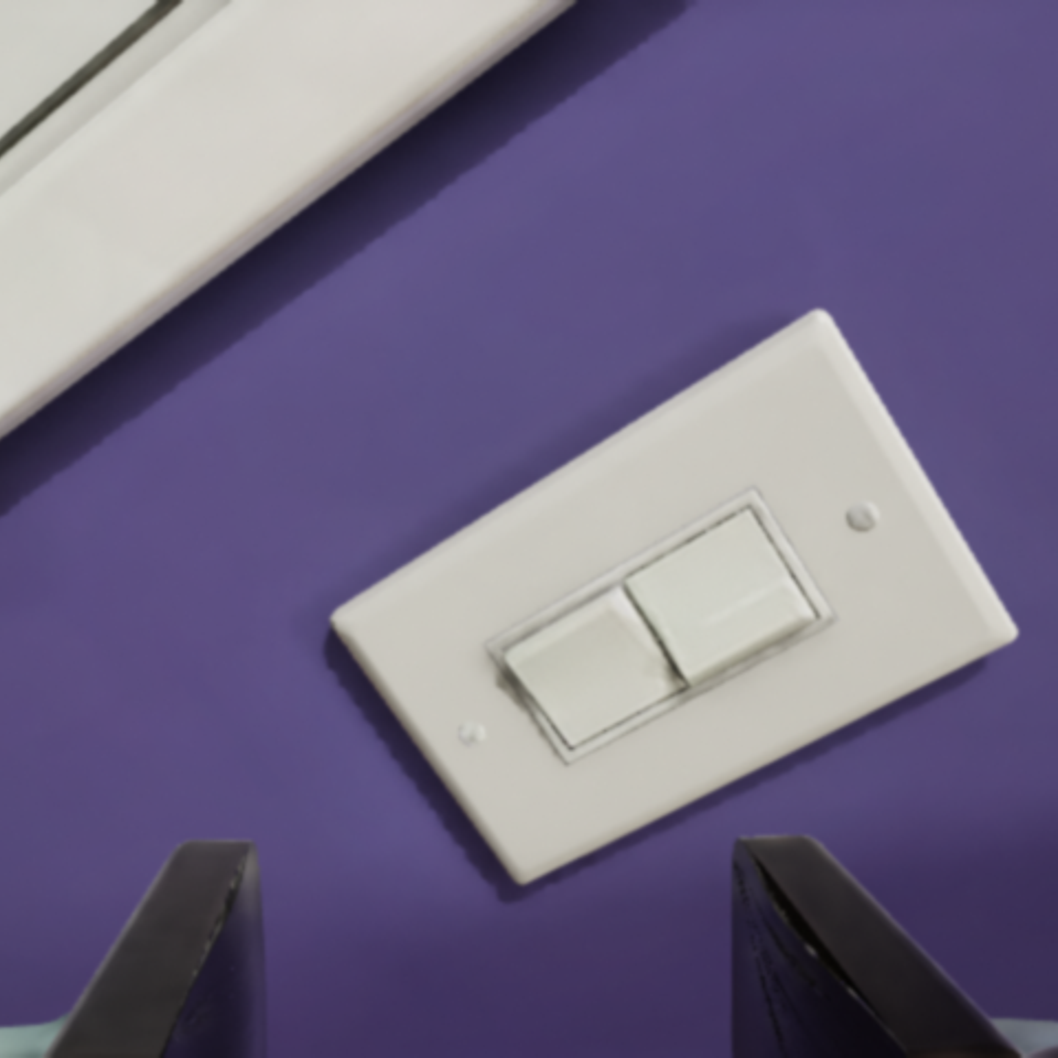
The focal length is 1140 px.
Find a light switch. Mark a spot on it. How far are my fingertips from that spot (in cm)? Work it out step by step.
Where the fingertips would meet: at (494, 949), depth ~ 9.8 cm
Light switch: at (466, 596), depth ~ 25.2 cm
Ahead = object depth - fingertip depth = 25.2 - 9.8 = 15.4 cm
Right of the fingertips ~ 0.2 cm
Down from the fingertips ~ -2.1 cm
Distance = sqrt(ahead**2 + right**2 + down**2) = sqrt(15.4**2 + 0.2**2 + (-2.1)**2) = 15.5 cm
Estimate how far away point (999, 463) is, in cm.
23.5
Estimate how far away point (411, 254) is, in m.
0.243
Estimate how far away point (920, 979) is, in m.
0.068
